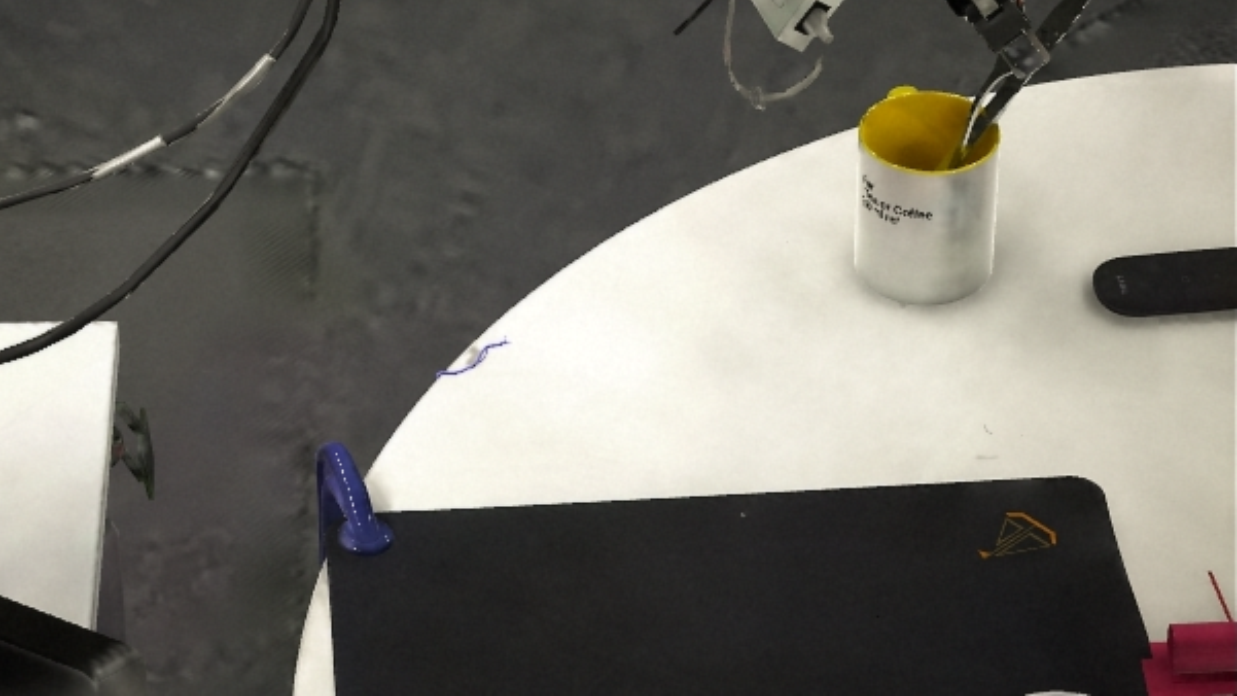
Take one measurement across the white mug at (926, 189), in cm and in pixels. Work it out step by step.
True span ≈ 12.5 cm
Opposite edges: (921, 304), (931, 91)
Span in the image = √((931 - 921)² + (304 - 91)²) = 213 px
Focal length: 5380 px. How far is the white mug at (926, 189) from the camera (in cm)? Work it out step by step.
Distance = focal length × true span / span in the image = 5380 × 12.5 / 213 = 315.7 cm
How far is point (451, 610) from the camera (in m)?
2.90
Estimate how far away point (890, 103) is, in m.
3.12
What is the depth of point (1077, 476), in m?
2.99
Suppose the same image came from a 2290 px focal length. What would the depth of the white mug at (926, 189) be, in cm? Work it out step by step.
Distance = focal length × true span / span in the image = 2290 × 12.5 / 213 = 134.4 cm
